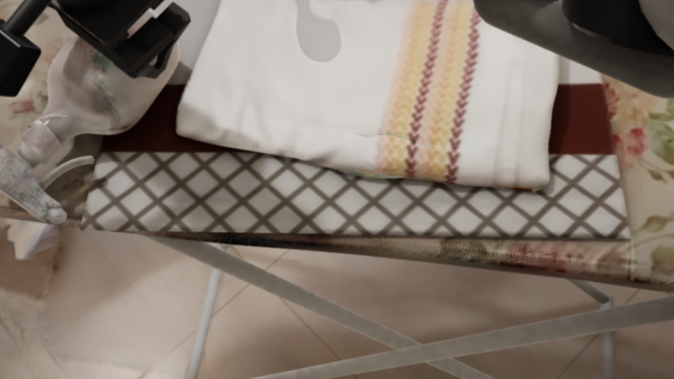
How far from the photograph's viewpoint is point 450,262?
1.938ft

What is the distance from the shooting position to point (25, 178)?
0.581 metres

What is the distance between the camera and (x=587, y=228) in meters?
0.573

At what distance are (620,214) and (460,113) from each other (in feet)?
0.514

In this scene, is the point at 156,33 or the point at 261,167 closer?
the point at 156,33

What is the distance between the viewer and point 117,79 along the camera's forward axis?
598 millimetres

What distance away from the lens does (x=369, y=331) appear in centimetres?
91.3

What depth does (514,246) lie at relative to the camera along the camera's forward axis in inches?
22.55

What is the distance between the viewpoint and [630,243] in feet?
1.866

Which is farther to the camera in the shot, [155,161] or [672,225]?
[155,161]

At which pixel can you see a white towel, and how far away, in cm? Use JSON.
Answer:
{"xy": [342, 112], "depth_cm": 62.8}

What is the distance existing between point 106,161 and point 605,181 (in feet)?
1.452

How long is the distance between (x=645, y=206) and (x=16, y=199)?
0.527 m

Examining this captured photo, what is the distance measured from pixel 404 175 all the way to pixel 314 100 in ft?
0.370

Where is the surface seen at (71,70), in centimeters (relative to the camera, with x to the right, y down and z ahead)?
(-22.7, -10.2, 59.0)

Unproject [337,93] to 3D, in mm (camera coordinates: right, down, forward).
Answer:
(1, -89, 644)

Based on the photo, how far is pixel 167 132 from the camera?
64.3 cm
